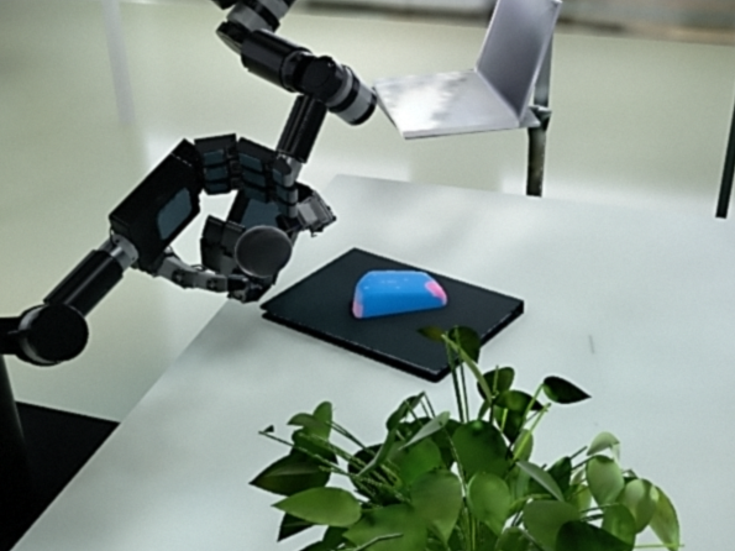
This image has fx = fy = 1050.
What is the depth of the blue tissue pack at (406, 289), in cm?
160.6
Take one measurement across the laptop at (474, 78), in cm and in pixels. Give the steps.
Actual size ≈ 36.0 cm
Endpoints: (403, 137), (560, 8)
Size in pixels = √((560 - 403)² + (137 - 8)²) = 203 px
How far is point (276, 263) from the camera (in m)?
1.44
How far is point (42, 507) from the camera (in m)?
1.75
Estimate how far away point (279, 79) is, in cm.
163.9
